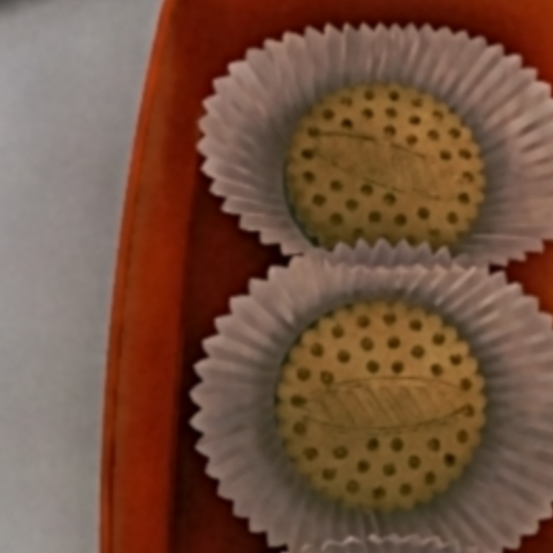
The distance from the yellow cookie at 401,445 to the white paper cup at 535,143 is 8 cm.
The camera depth at pixel 380,474 is 11 cm.
Along the camera's viewing axis, the yellow cookie at 401,445 is 12 cm out.
Pixel 342,493 lies at a distance from pixel 457,461 of about 3 cm.
distance from pixel 185,440 to pixel 436,233 is roughly 8 cm
The depth of the white paper cup at 535,143 is 12 cm.
Along the camera's viewing axis, pixel 342,493 is 11 cm out.
From where the picture was taken, pixel 436,233 is about 13 cm away.
